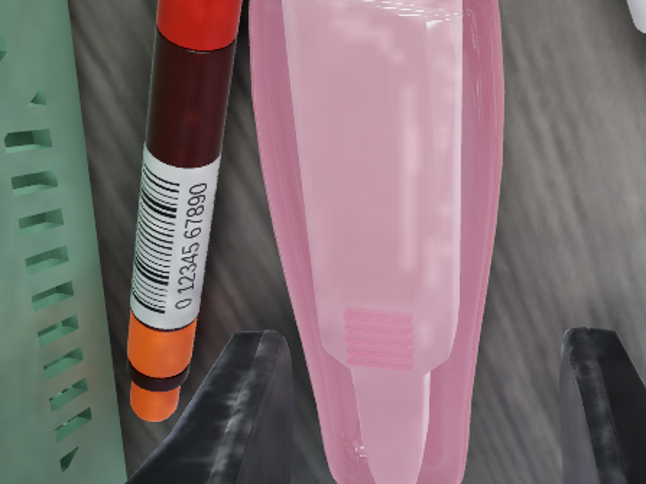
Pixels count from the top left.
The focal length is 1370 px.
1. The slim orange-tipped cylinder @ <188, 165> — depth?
The camera is separated from the slim orange-tipped cylinder @ <188, 165> by 17.4 cm.
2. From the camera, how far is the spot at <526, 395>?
The photo places the spot at <526, 395> at a depth of 20.1 cm.
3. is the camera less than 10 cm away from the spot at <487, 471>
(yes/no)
No.
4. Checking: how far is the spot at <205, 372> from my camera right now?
The range from the camera to the spot at <205, 372> is 21.3 cm.
